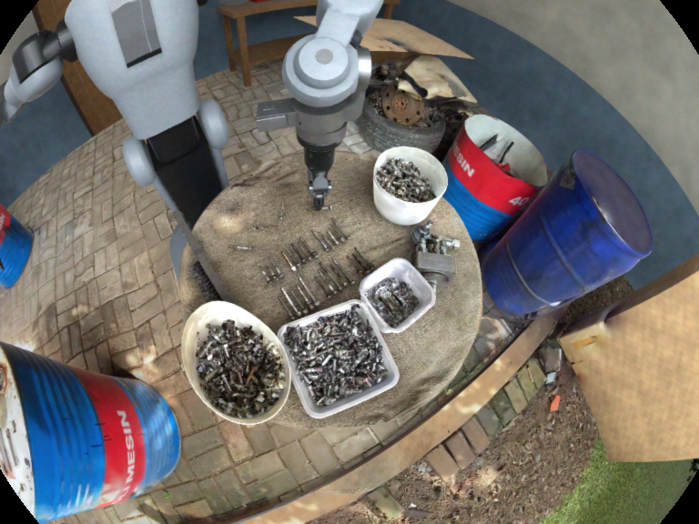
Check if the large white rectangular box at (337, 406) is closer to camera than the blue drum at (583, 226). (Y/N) Y.
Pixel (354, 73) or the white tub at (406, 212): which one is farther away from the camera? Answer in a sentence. The farther one is the white tub at (406, 212).
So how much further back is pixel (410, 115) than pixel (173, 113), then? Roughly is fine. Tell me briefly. Approximately 1.16 m.
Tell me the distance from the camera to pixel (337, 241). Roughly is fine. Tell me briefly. Roughly 0.52 m.
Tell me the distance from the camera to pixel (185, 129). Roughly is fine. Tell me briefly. Somewhere near 0.52 m.
